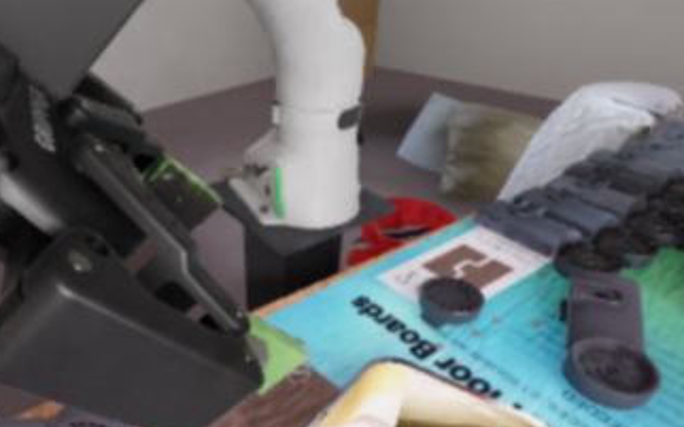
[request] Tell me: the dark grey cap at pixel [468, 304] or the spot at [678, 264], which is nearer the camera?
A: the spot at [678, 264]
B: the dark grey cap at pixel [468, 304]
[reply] B
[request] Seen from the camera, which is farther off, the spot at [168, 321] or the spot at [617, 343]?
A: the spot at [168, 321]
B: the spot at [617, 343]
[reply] B
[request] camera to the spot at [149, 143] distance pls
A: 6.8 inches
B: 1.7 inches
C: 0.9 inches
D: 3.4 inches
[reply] A
